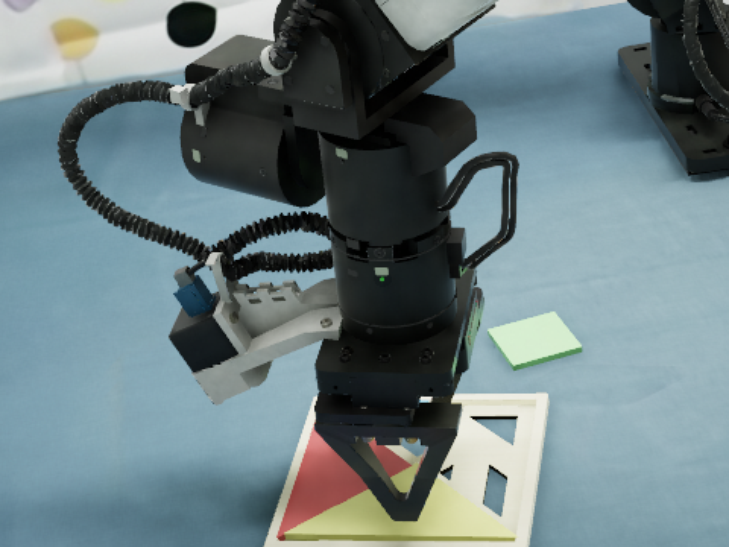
**Question:** Could you estimate how far the spot at (293, 56) is from the camera (centimeters)? Just the number.
**Answer:** 73.9

**Question:** How far from the camera would you say the spot at (134, 388) is (centimeters)? Just the number.
**Answer:** 103.9

**Question:** i need the depth for the spot at (667, 175)
Use centimeters. Just the number.
**Answer:** 118.5

**Question:** If I'm looking through this camera, how far away is the spot at (290, 368) (centimeters)? Just the number.
**Answer:** 103.7

**Question:** the depth at the spot at (580, 392) (centimeters)? Just the number.
**Answer:** 97.9

**Question:** For this image, determine the depth of the spot at (227, 344). Use centimeters. Just the number.
**Answer:** 86.2

**Question:** Give me the range from the camera to the spot at (433, 303). Use centimeters. Just the number.
**Answer:** 82.1

**Question:** dist the spot at (293, 56) to the spot at (580, 392) (centimeters)? Just the number.
**Answer:** 32.4

